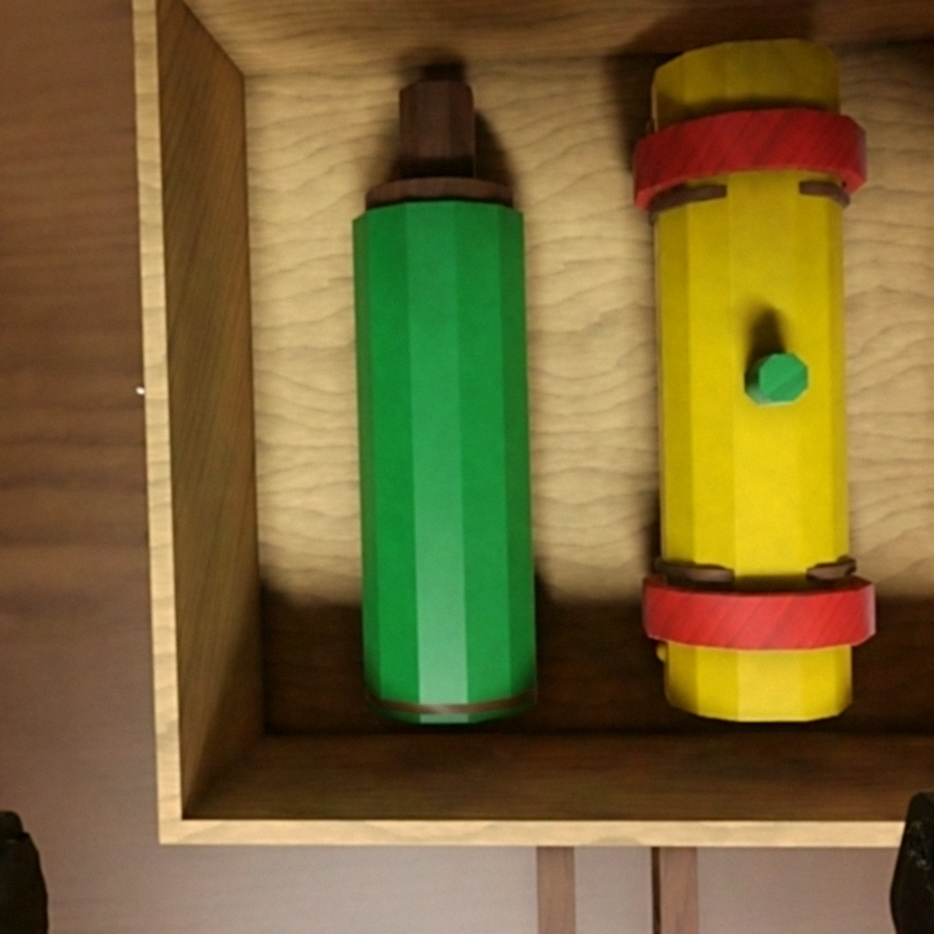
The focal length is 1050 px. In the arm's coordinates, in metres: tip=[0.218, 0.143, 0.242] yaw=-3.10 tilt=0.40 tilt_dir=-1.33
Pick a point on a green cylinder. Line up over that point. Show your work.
Green cylinder: at (425, 292)
Spot straight below the gripper: (513, 606)
Error right in the image ≈ -0.019 m
Error up in the image ≈ 0.074 m
Image right, in the arm's axes = (cos(yaw), sin(yaw)) = (cos(-3.10), sin(-3.10)) = (-0.999, -0.042)
Image up, in the arm's axes = (-sin(yaw), cos(yaw)) = (0.042, -0.999)
Move = error right · image right + error up · image up = -0.019 · (-0.999, -0.042) + 0.074 · (0.042, -0.999) = (0.022, -0.073) m
Target = tip + move = (0.218, 0.143) + (0.022, -0.073) = (0.240, 0.070) m
Length of the move = √(0.022² + (-0.073)²) = 0.076 m
Lined up to begin with (within 0.02 m)? 0.076 ≥ 0.02, so no
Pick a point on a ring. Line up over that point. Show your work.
Ring: at (841, 138)
Spot straight below the gripper: (513, 606)
Error right in the image ≈ 0.072 m
Error up in the image ≈ 0.104 m
Image right, in the arm's axes = (cos(yaw), sin(yaw)) = (cos(-3.10), sin(-3.10)) = (-0.999, -0.042)
Image up, in the arm's axes = (-sin(yaw), cos(yaw)) = (0.042, -0.999)
Move = error right · image right + error up · image up = 0.072 · (-0.999, -0.042) + 0.104 · (0.042, -0.999) = (-0.068, -0.107) m
Target = tip + move = (0.218, 0.143) + (-0.068, -0.107) = (0.150, 0.036) m
Length of the move = √((-0.068)² + (-0.107)²) = 0.127 m
Lined up to begin with (within 0.02 m)? 0.127 ≥ 0.02, so no
